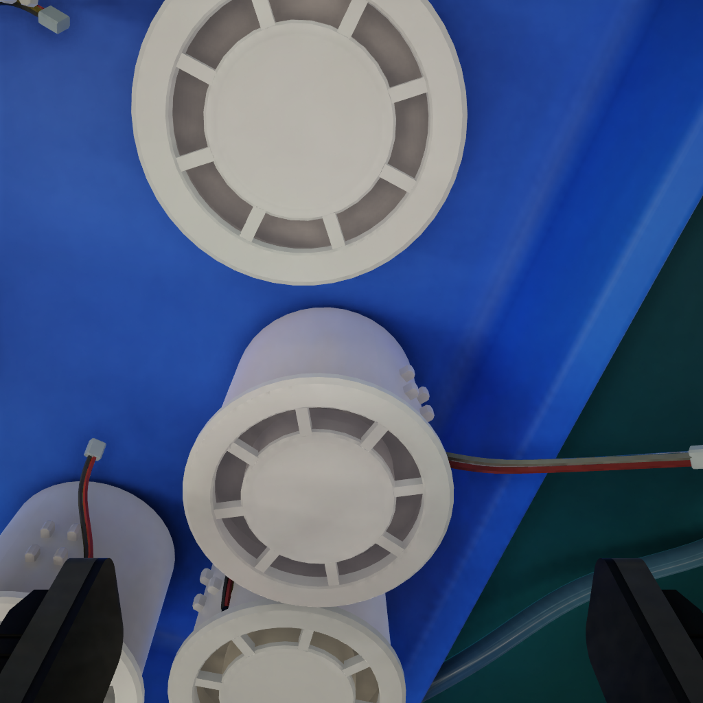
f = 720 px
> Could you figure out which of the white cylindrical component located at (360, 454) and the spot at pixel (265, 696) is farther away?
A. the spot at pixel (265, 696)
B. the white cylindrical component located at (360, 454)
A
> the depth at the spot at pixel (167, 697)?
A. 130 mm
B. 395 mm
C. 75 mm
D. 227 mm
D
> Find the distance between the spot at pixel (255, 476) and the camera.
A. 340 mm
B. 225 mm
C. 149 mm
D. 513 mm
C
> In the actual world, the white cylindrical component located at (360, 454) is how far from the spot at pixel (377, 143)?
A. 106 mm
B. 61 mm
B
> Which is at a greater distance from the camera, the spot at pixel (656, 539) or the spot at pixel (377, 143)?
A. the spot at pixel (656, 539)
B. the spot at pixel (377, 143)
A
